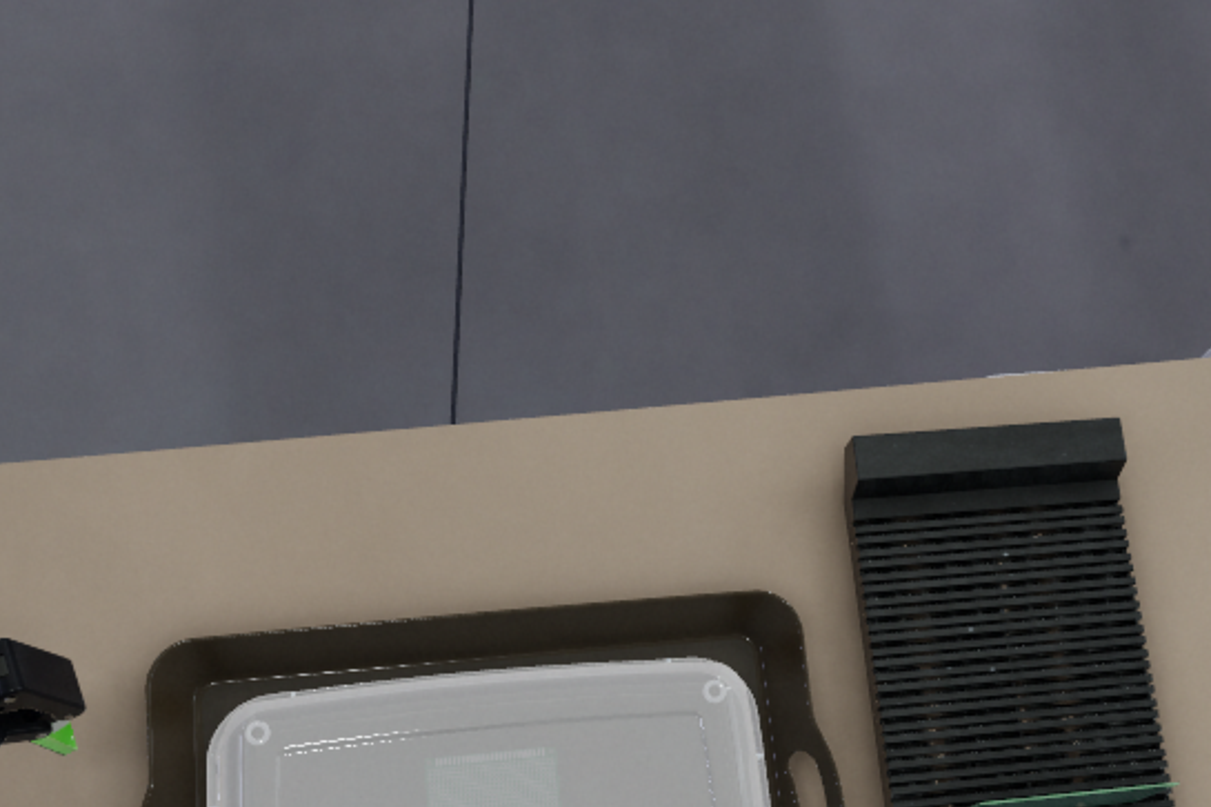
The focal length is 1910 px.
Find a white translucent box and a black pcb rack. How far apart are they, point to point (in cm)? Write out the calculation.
White translucent box: pixel (443, 796), depth ~ 104.7 cm
Black pcb rack: pixel (974, 470), depth ~ 120.4 cm
Gap in the image plane ~ 35.9 cm
Depth gap = 120.4 - 104.7 = 15.7 cm
Distance = sqrt(gap in the image plane**2 + depth gap**2) = sqrt(35.9**2 + 15.7**2) = 39.2 cm
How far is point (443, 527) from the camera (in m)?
1.199
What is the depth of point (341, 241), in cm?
219.1
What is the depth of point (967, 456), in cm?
120.6
